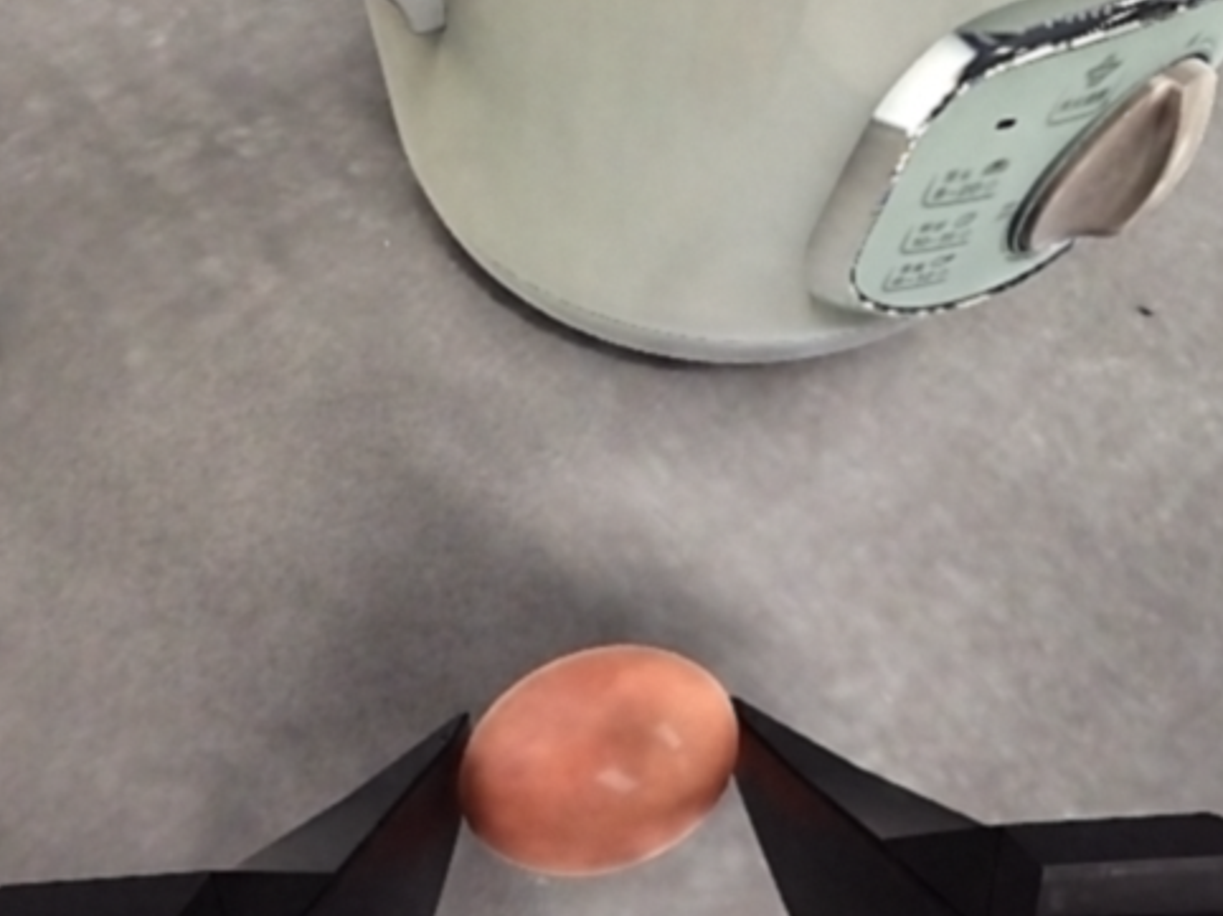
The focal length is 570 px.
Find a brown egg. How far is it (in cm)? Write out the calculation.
Pixel: (546, 759)
Endpoints: (469, 826), (727, 697)
Apparent span = sqrt((727 - 469)^2 + (826 - 697)^2) = 288 px
True span: about 5.4 cm
Depth = focal length * true span / apparent span = 570 * 5.4 / 288 = 10.7 cm
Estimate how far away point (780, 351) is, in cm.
17.9
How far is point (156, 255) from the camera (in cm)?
23.5
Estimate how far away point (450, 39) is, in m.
0.130
